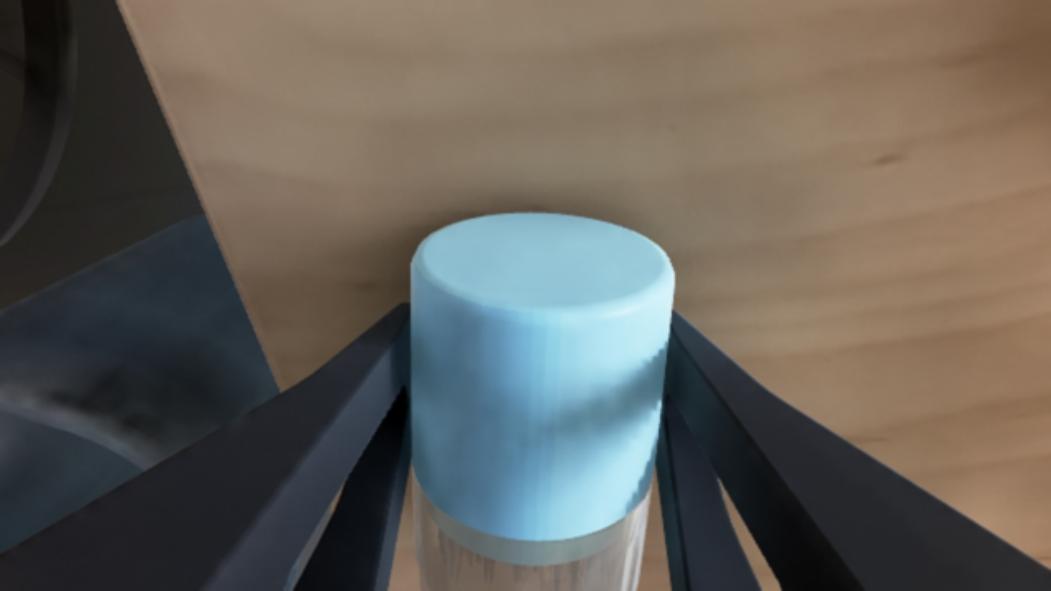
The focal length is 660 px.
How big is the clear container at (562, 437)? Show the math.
True size ≈ 5.2 cm
Opposite edges: (542, 213), (542, 540)
Size in the image = 540 − 213 = 327 px
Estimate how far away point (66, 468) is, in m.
0.477
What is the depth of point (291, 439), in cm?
6.7
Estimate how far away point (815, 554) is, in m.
0.055
